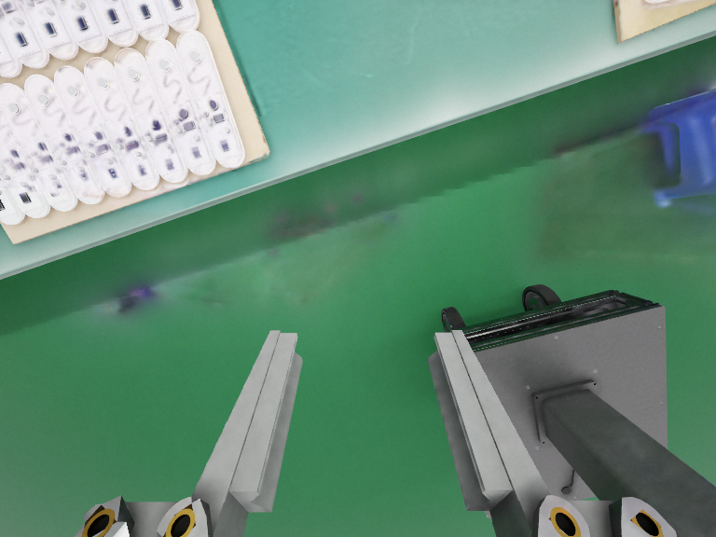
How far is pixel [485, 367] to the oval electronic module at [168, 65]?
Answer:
about 0.862 meters
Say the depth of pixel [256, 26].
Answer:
about 0.284 meters
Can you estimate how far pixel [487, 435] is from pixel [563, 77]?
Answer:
about 0.402 meters
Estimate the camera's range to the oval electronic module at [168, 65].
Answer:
about 0.281 meters
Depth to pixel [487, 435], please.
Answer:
about 0.080 meters
